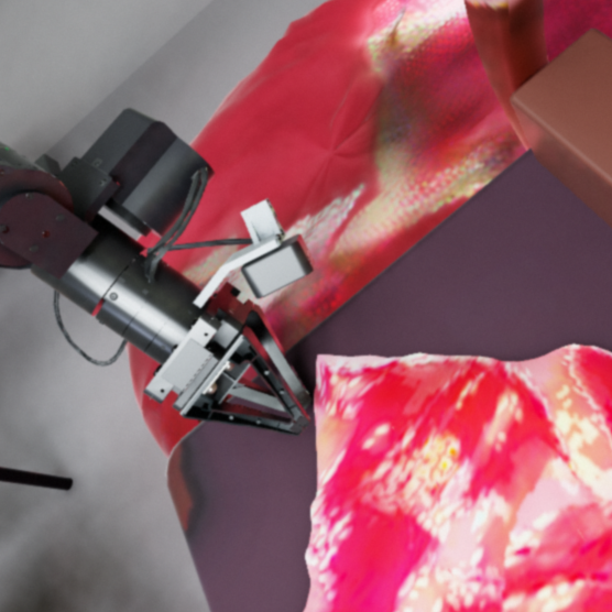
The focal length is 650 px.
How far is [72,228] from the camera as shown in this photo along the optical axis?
385 mm

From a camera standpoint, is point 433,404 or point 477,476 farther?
point 433,404

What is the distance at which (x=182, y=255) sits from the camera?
881 mm

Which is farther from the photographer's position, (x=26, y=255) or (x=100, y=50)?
(x=100, y=50)

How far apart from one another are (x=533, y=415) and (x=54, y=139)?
1.571 meters

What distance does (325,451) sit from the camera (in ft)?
1.520

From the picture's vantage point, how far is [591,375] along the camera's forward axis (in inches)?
14.99

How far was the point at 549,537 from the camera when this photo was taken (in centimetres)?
35.5

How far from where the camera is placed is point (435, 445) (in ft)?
1.338

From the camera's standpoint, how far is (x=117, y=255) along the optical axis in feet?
1.400

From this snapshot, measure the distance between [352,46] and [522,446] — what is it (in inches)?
25.33

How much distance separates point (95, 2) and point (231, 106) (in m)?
1.147

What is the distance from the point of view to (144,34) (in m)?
1.635

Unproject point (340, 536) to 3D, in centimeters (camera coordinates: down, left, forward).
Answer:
(14.4, -2.3, 42.4)

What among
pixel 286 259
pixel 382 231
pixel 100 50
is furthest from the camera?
pixel 100 50

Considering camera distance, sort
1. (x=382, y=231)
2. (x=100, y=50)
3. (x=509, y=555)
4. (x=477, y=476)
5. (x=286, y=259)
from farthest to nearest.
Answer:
(x=100, y=50)
(x=382, y=231)
(x=286, y=259)
(x=477, y=476)
(x=509, y=555)

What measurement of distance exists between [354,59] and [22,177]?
580 millimetres

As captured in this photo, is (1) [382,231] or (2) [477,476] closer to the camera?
(2) [477,476]

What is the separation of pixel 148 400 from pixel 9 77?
146.4 centimetres

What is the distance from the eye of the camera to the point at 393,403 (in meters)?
0.434

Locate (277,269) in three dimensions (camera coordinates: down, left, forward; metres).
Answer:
(-0.024, 0.017, 0.415)

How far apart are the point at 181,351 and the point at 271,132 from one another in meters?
0.531

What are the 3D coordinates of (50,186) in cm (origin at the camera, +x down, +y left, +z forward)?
(-6.8, 14.2, 37.2)
